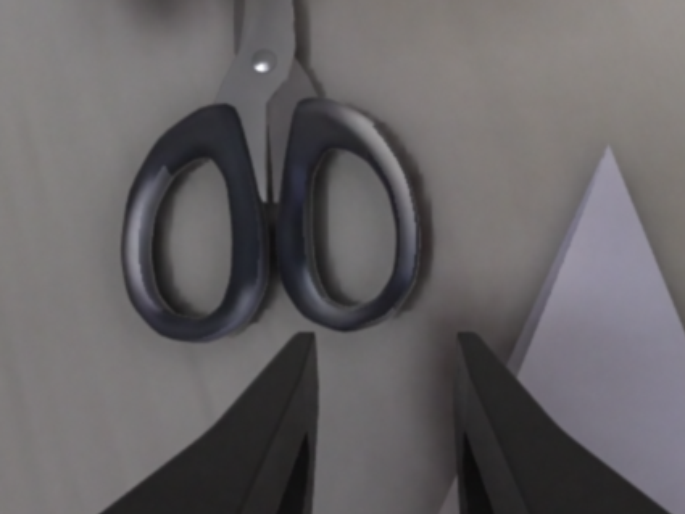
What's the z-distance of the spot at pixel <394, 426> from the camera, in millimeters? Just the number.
162
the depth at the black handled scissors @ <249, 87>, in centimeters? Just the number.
16.6
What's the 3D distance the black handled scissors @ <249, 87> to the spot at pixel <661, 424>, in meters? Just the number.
0.113
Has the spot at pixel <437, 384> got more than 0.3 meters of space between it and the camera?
no
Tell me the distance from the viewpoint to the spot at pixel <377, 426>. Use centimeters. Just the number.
16.2
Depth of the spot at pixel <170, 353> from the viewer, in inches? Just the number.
6.6
